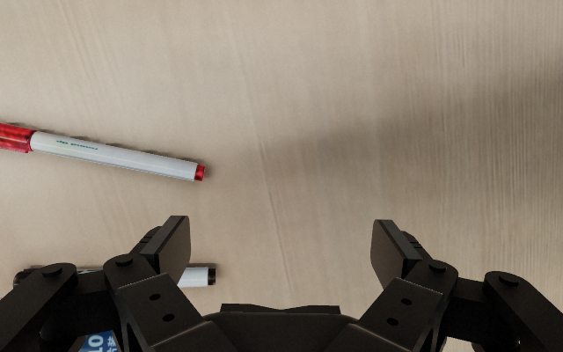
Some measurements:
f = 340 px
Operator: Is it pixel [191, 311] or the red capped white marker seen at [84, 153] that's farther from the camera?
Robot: the red capped white marker seen at [84, 153]
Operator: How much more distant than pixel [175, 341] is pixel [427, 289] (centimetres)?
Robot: 2.2 cm
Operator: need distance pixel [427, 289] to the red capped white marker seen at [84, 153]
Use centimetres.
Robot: 22.8 cm
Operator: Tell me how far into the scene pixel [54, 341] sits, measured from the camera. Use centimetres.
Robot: 9.8 cm
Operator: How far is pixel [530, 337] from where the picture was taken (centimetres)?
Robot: 7.9 cm
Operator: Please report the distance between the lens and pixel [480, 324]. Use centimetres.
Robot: 9.9 cm
